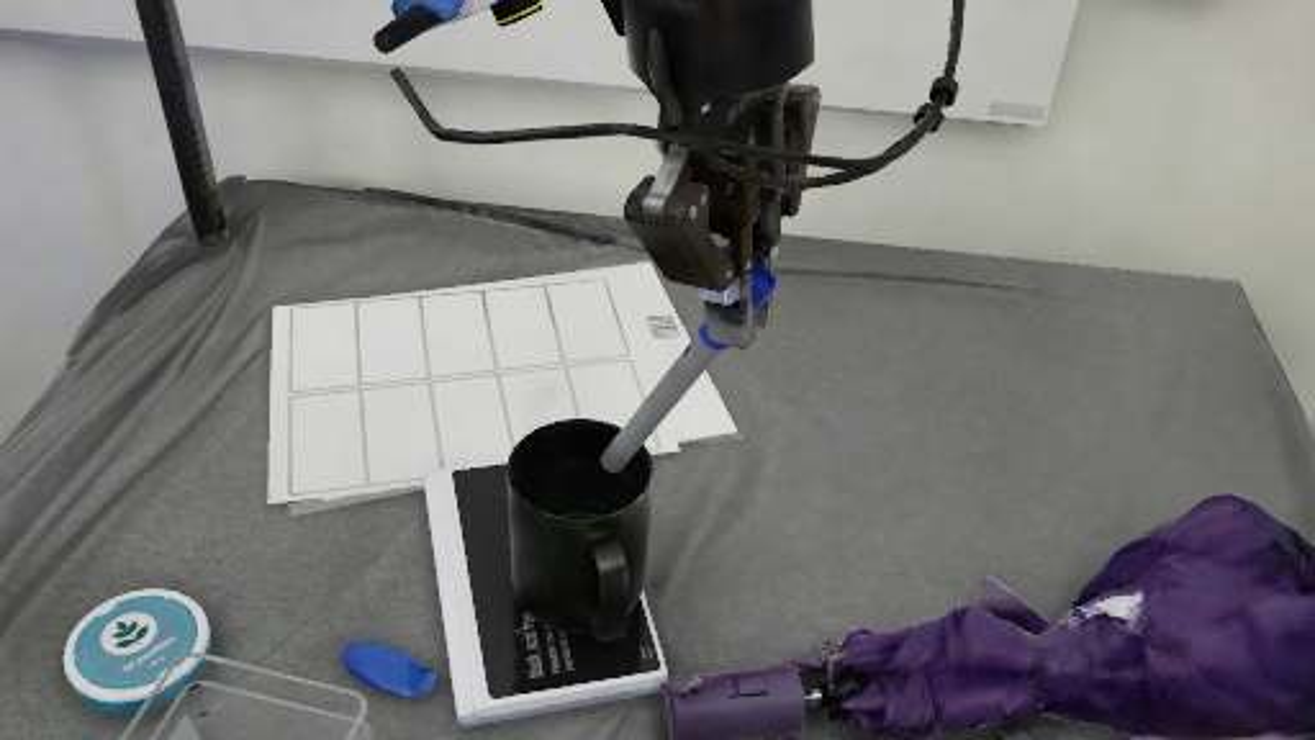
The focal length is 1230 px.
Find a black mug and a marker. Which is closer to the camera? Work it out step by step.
Black mug: at (556, 563), depth ≈ 67.4 cm
Marker: at (674, 389), depth ≈ 59.9 cm
Depths: 59.9 < 67.4
Answer: marker
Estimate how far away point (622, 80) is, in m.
1.018
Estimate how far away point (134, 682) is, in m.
0.680
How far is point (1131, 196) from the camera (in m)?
1.035
